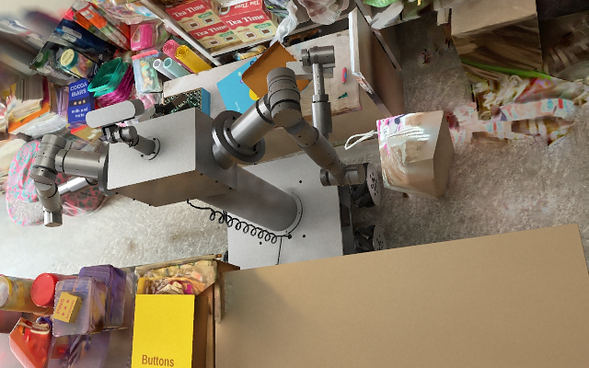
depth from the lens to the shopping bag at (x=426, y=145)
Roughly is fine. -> Around 1.9 metres.
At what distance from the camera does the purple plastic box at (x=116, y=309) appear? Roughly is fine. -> Around 1.7 metres.
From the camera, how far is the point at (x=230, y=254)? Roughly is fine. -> Around 2.3 metres.
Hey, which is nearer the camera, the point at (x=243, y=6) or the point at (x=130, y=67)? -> The point at (x=243, y=6).
